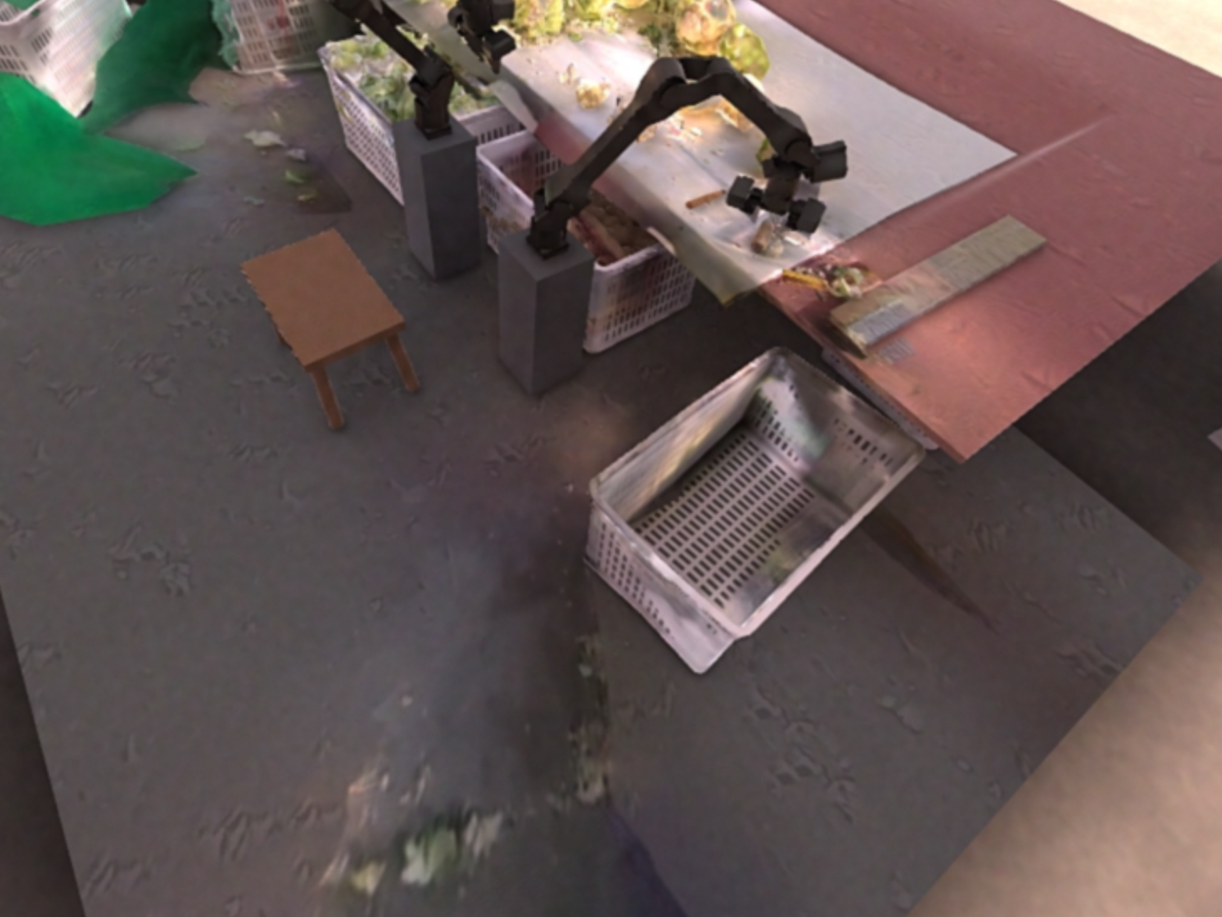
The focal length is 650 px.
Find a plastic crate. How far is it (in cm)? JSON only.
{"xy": [758, 458], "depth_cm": 145.5}
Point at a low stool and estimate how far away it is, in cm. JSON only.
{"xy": [334, 299], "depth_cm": 135.3}
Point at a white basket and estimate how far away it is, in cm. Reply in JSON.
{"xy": [367, 133], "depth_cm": 181.6}
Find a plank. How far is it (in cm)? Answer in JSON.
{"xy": [869, 314], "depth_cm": 122.4}
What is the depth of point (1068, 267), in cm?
134.2
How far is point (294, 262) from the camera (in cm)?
140.7
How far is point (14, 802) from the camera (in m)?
1.060
